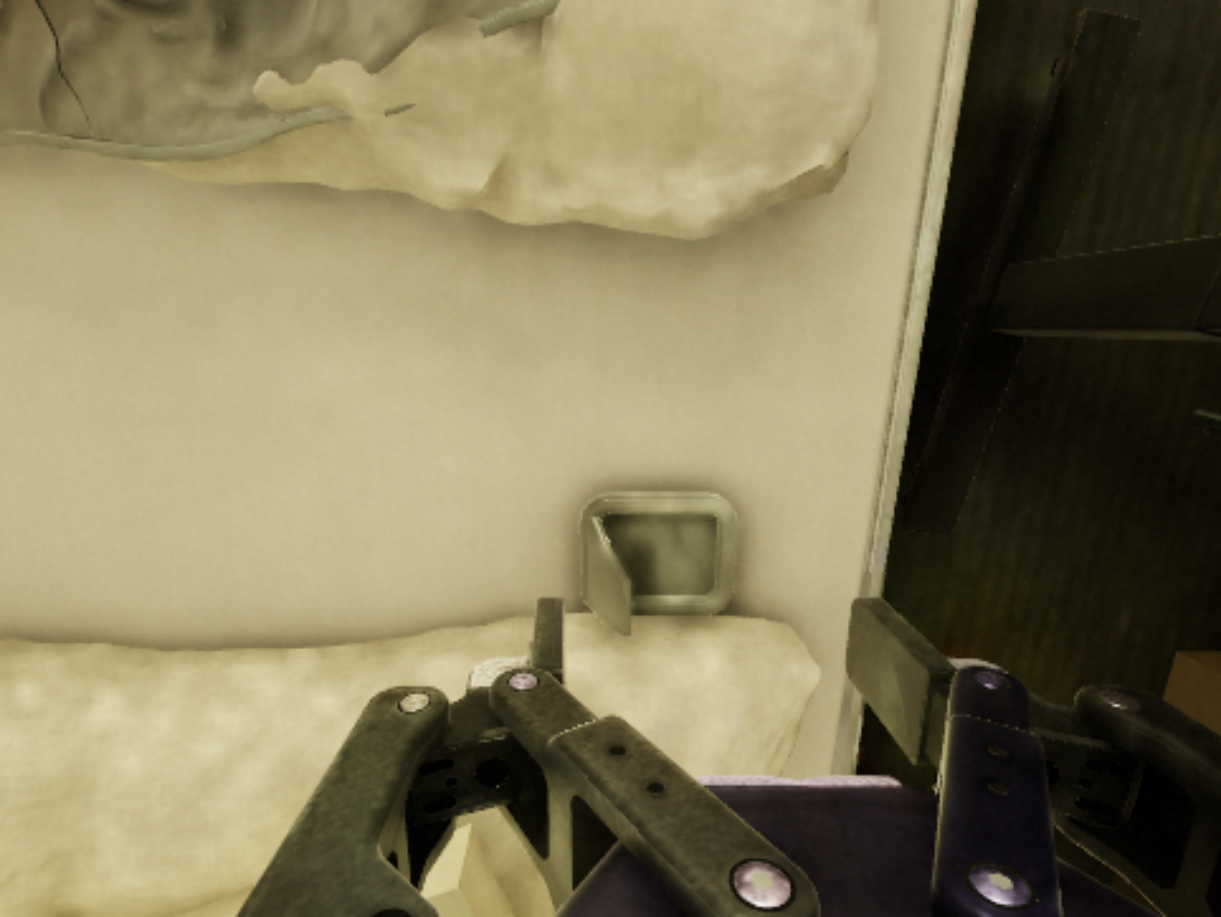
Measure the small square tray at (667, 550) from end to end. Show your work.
Physical size ≈ 5.1 cm
Edges: (580, 563), (733, 563)
Apparent size = 733 - 580 = 153 px
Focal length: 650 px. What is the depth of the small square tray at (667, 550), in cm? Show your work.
Depth = focal length * physical size / apparent size = 650 * 5.1 / 153 = 21.7 cm
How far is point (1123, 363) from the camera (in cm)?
93.8
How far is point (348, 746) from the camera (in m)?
0.099
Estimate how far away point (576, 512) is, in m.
0.221
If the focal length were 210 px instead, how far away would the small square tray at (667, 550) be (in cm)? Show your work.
Depth = focal length * physical size / apparent size = 210 * 5.1 / 153 = 7.0 cm
